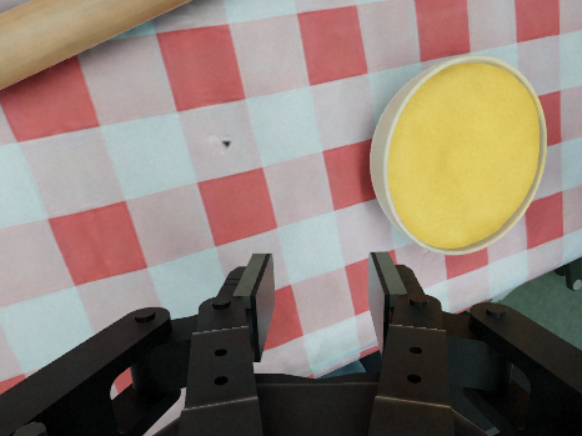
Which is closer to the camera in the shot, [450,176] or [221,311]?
[221,311]

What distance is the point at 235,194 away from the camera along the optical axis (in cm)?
26.4

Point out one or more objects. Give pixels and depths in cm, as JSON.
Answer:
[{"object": "brown wooden rolling pin", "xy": [88, 4], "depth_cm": 20.2}]

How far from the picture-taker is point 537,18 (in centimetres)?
30.3

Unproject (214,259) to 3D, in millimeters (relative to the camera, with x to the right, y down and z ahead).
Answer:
(-47, 25, 270)

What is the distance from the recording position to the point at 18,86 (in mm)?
224

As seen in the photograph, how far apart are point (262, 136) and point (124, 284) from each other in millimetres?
117

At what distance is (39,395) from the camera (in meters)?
0.085

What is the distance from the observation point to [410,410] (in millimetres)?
65

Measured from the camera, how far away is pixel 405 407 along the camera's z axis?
6.5 centimetres

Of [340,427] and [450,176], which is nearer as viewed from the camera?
[340,427]

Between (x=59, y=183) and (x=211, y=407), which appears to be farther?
(x=59, y=183)

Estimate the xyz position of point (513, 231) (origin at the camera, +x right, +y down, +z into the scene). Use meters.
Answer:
(0.179, 0.011, 0.337)

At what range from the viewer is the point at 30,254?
241 mm

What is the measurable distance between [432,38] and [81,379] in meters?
0.280

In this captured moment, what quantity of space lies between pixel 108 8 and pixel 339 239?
181 mm

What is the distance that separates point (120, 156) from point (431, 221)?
0.592 feet

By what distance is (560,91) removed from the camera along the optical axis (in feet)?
1.060
